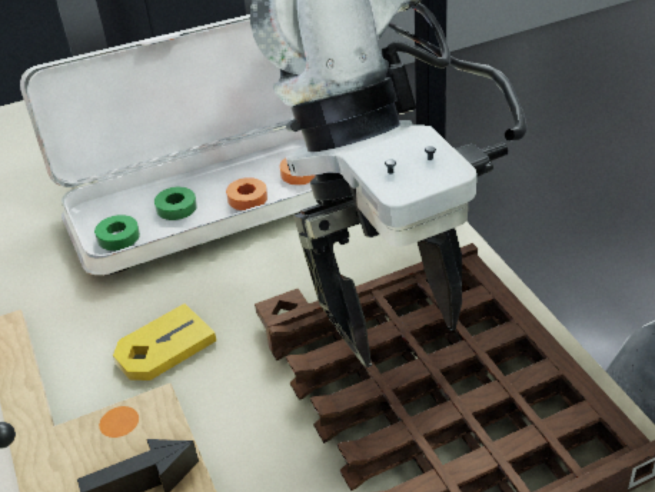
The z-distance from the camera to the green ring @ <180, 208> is 25.7 inches.
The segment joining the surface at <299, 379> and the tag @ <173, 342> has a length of 3.4 inches.
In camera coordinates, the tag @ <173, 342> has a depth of 22.0 inches.
